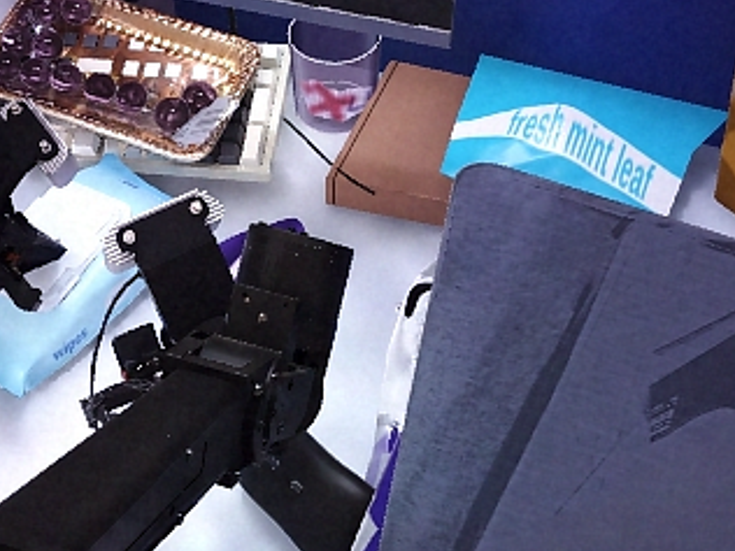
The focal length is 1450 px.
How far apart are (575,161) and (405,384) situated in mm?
247

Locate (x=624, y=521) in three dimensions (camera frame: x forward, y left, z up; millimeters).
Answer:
(908, -157, -151)

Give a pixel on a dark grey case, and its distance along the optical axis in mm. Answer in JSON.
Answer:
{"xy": [596, 349], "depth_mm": 993}

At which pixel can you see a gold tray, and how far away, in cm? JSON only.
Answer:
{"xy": [152, 112], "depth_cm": 123.1}

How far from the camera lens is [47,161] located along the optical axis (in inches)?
39.08

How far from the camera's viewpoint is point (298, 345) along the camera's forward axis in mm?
789

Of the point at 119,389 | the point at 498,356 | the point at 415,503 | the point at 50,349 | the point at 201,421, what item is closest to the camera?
the point at 201,421

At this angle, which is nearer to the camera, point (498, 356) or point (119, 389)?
point (119, 389)

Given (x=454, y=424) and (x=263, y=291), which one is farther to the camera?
(x=454, y=424)

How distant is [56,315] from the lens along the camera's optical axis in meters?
1.087

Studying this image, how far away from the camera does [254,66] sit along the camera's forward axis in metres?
1.222

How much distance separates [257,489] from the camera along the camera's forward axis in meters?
1.016

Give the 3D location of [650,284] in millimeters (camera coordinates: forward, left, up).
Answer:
(1031, -197, -6)

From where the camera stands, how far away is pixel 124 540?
0.600 meters

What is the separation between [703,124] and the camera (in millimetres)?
1227

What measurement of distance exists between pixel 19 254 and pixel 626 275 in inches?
16.96

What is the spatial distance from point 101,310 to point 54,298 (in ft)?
0.139

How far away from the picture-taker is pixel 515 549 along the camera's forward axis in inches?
35.20

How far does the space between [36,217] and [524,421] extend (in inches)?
16.99
